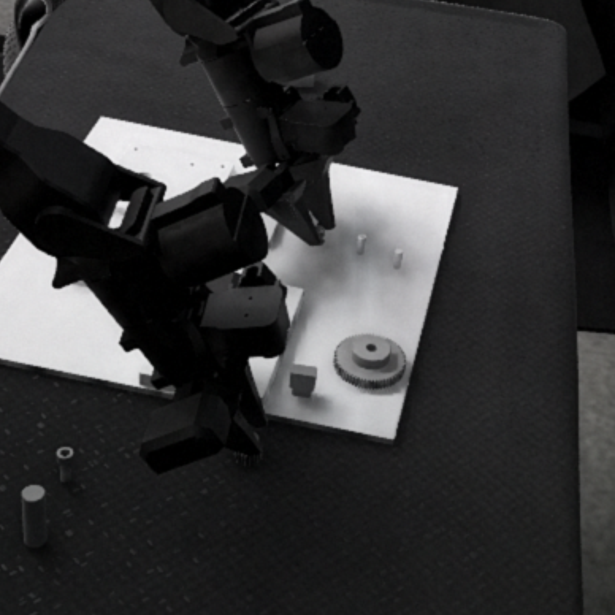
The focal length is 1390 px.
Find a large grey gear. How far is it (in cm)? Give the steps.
Position in the image: (374, 357)
Endpoints: (332, 361), (405, 361)
Span in the image = 405 - 332 = 73 px
True span ≈ 6.3 cm
Depth = focal length · true span / span in the image = 1390 · 6.3 / 73 = 120.0 cm
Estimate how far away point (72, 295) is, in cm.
123.0
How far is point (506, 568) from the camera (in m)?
1.058
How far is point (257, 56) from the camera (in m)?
1.226
